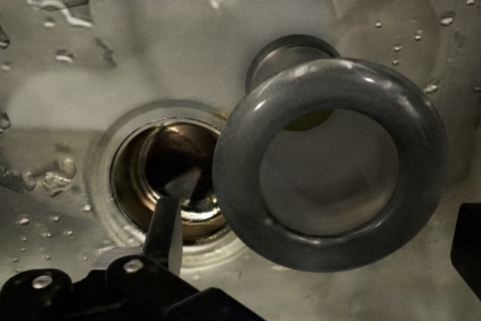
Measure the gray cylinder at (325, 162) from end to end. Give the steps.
Actual span ~ 8.2 cm
Opposite edges: (227, 120), (435, 209)
Span in pixels = sqrt((435 - 227)**2 + (209 - 120)**2) = 226 px
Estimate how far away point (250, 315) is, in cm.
9.1
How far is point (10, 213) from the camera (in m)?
0.34
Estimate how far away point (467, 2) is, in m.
0.28
